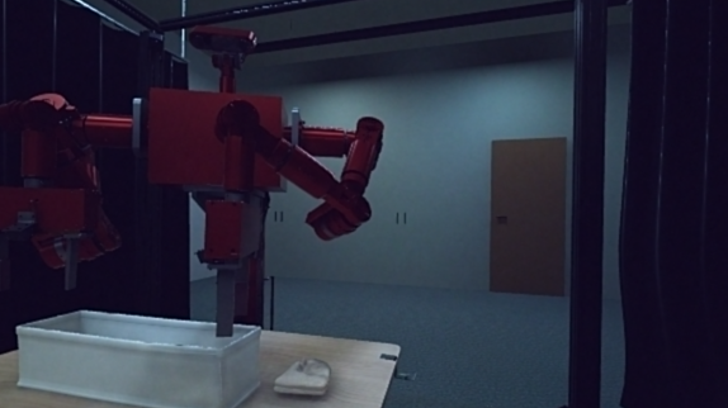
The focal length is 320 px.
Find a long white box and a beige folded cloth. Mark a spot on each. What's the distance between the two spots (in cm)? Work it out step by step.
Long white box: pixel (170, 379), depth ≈ 47.7 cm
Beige folded cloth: pixel (310, 382), depth ≈ 51.6 cm
Offset in the image plane ≈ 20.2 cm
Depth offset = 51.6 − 47.7 = 3.9 cm
Straight-line distance = √(offset in the image plane² + depth offset²) = √(20.2² + 3.9²) = 20.6 cm
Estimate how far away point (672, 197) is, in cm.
128.1
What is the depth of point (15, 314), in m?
1.466
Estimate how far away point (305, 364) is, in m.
0.586
